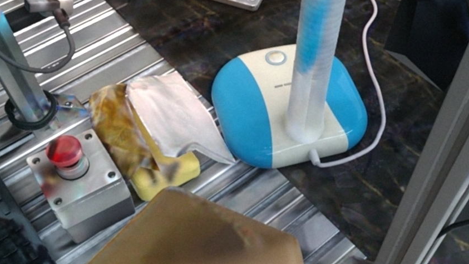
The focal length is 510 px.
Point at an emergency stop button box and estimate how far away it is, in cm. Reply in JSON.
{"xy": [98, 183], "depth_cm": 47.8}
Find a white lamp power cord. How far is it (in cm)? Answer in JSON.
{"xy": [341, 162], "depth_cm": 55.7}
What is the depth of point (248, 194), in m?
0.567
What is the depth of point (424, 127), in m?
0.628
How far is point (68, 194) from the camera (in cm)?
47.0
